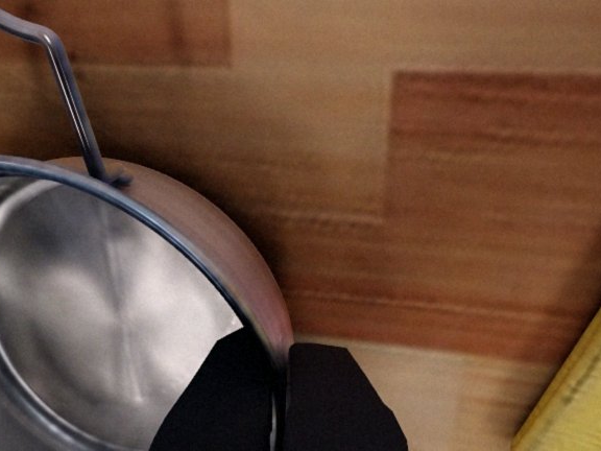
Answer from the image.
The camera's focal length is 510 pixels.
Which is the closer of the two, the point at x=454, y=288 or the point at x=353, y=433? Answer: the point at x=353, y=433
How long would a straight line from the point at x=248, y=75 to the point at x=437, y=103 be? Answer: 3.6 cm
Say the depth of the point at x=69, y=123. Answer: 11.0 cm
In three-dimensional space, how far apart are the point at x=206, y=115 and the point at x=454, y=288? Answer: 6.3 cm
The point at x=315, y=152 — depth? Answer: 10.2 cm
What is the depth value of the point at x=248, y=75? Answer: 9.9 cm
